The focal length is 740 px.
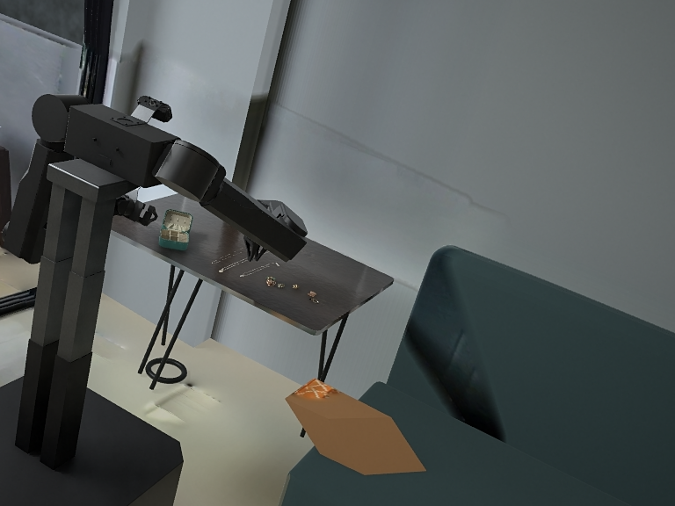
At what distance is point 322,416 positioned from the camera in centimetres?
218.0

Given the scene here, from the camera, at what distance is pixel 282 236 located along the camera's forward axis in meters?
1.962

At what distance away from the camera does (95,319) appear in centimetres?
190.9

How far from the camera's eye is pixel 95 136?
179.2cm

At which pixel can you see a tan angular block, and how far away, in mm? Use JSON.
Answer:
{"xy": [363, 430], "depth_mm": 2215}

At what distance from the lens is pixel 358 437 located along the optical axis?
219.9 cm

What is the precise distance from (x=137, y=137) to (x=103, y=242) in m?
0.278

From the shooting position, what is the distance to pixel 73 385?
76.25 inches

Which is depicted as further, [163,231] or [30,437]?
[163,231]

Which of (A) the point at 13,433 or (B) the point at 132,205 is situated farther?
(B) the point at 132,205

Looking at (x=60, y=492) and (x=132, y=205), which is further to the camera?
(x=132, y=205)

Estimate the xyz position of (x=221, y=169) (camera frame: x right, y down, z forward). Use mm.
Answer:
(-281, -204, 1794)

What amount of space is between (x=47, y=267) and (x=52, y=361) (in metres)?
0.288

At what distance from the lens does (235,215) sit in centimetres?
185.3

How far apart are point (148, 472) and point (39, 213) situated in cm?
78.4

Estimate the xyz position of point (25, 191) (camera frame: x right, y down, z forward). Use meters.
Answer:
(-0.815, -0.162, 1.936)

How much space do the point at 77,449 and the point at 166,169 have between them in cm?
91.7

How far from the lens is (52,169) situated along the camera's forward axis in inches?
68.70
